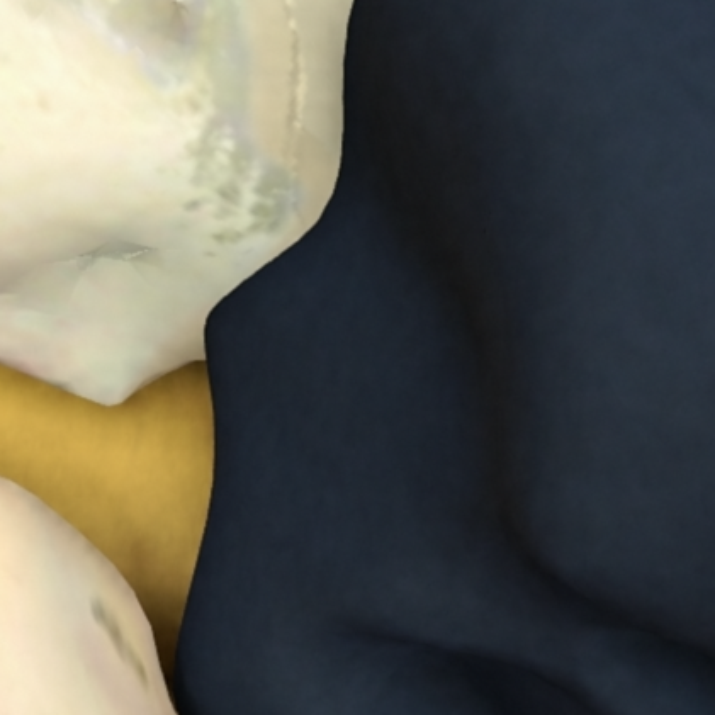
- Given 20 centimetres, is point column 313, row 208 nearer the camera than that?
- yes
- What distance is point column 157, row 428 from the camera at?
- ~16.7 centimetres
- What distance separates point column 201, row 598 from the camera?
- ~12.5 centimetres
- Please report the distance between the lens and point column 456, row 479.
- ~9.1 centimetres
